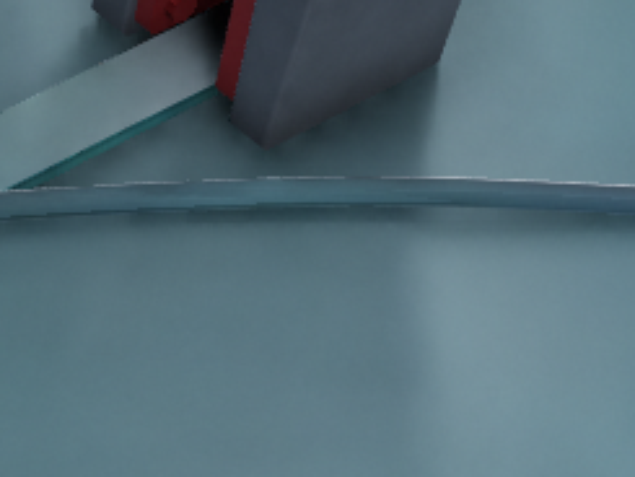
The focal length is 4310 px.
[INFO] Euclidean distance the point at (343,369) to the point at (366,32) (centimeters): 3.4
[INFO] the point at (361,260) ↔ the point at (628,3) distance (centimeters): 4.8
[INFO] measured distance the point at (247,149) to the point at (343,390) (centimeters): 3.0
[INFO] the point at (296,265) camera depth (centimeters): 37.0
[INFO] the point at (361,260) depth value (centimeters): 37.2
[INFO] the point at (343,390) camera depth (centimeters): 35.9
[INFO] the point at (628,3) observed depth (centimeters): 40.5
